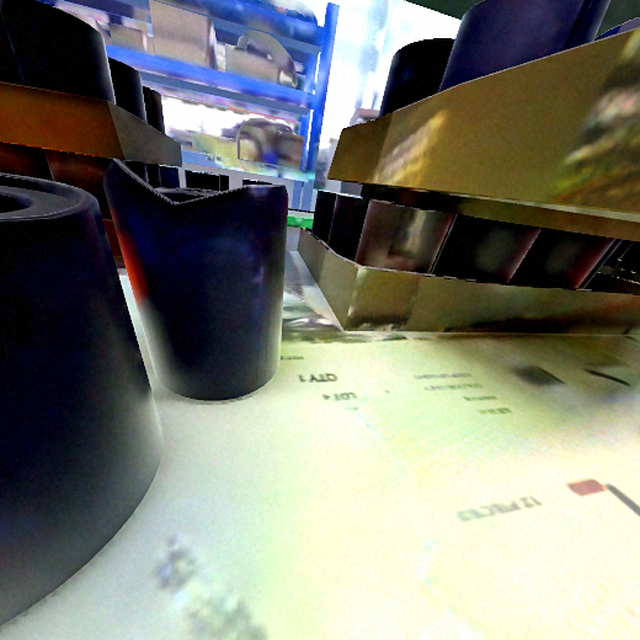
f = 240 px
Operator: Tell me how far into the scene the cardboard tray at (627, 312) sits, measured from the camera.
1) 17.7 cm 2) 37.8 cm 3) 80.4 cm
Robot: 2
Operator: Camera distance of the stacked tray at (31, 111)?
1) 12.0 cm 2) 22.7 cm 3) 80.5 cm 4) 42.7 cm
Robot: 2
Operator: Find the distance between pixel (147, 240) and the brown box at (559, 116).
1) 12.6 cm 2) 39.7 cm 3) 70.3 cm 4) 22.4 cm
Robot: 4
